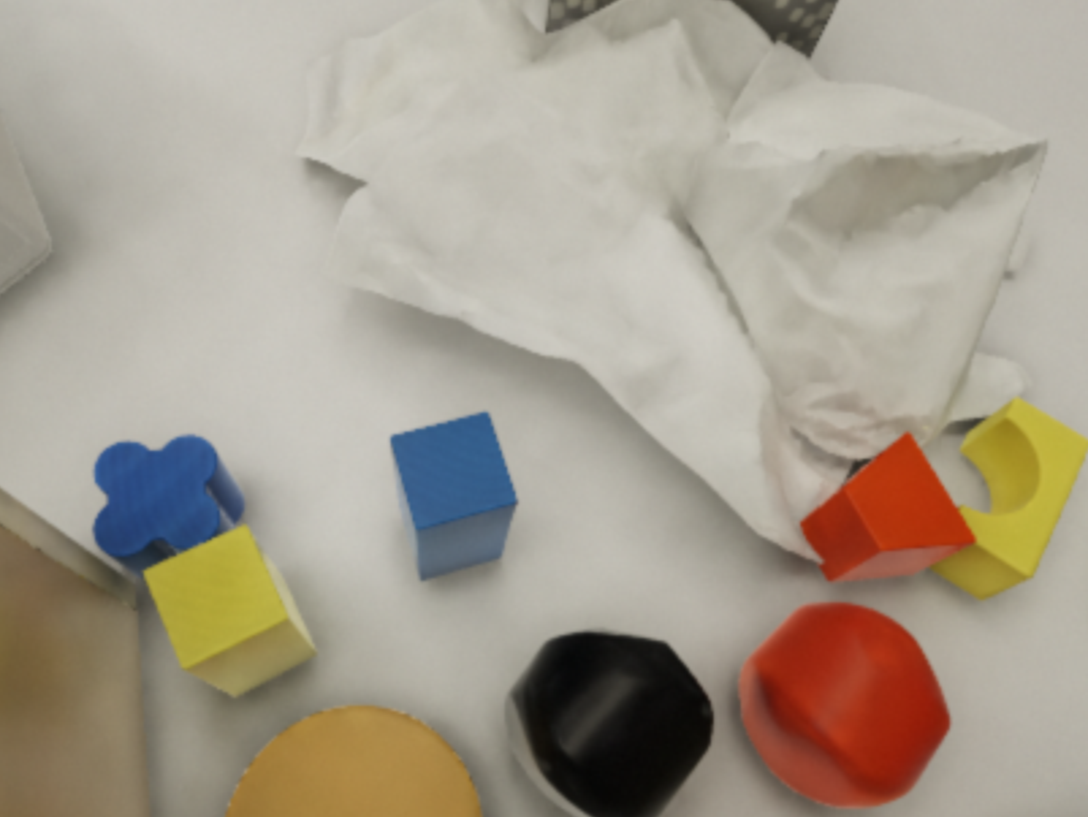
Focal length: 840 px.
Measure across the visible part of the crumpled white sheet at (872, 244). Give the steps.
True size ≈ 13.3 cm
Edge pixels: (805, 435), (926, 95)
Size in pixels = √((926 − 805)² + (435 − 95)²) = 361 px
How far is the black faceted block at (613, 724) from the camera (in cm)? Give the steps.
True size ≈ 5.4 cm
Edge pixels: (528, 665), (688, 776)
Size in pixels = √((688 − 528)² + (776 − 665)²) = 195 px
Distance from the camera = focal length × true size ÷ size in pixels = 840 × 5.4 ÷ 195 = 23.3 cm
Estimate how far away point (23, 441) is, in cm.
29.2
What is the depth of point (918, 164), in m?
0.263
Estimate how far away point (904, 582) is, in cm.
30.0
